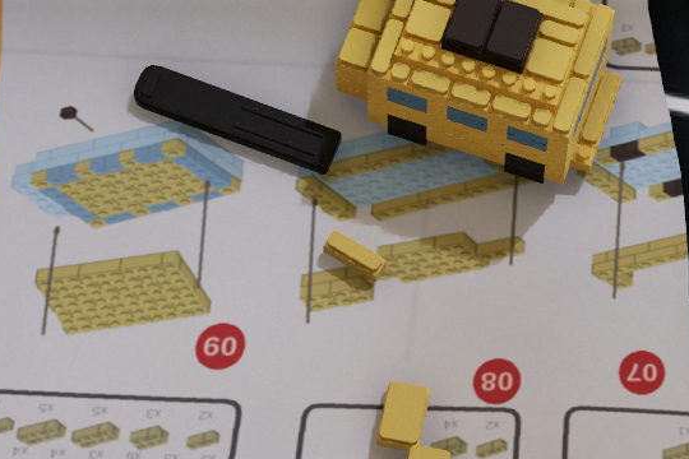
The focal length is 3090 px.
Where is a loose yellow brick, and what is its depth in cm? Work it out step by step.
Position in the image: (361, 264)
Opposite edges: (327, 239), (382, 271)
Size in the image = √((382 - 327)² + (271 - 239)²) = 64 px
True size ≈ 1.2 cm
Distance = focal length × true size / size in the image = 3090 × 1.2 / 64 = 57.9 cm
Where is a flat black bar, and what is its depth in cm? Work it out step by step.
Position in the image: (271, 139)
Opposite edges: (136, 81), (335, 154)
Size in the image = √((335 - 136)² + (154 - 81)²) = 212 px
True size ≈ 4.1 cm
Distance = focal length × true size / size in the image = 3090 × 4.1 / 212 = 59.8 cm
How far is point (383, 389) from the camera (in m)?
0.570
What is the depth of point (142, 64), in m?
0.595
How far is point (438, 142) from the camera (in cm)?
58.4
